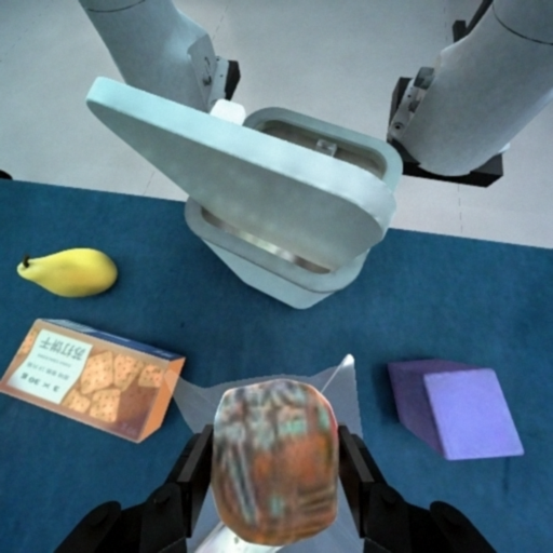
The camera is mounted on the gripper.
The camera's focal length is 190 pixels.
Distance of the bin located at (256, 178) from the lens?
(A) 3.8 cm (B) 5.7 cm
B
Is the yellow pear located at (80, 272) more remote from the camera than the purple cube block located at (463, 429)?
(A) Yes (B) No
A
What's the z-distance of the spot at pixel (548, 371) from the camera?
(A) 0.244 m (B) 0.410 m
A
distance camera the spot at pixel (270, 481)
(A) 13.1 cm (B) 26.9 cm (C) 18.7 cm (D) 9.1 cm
D
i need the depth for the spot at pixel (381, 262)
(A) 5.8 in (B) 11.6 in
B
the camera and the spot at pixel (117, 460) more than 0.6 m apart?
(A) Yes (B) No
B
